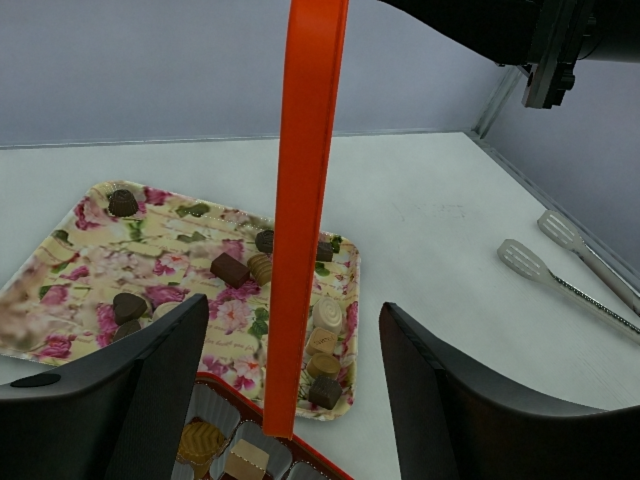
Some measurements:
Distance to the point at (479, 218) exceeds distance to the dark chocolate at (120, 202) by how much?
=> Just about 18.6 cm.
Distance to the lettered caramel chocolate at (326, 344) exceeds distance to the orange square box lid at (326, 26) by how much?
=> Just about 27.4 cm.
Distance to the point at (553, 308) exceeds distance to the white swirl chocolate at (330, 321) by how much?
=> Just about 12.1 cm.
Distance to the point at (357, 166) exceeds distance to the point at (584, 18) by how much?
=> Just about 48.0 cm.
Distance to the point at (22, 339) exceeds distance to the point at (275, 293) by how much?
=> Just about 18.4 cm.
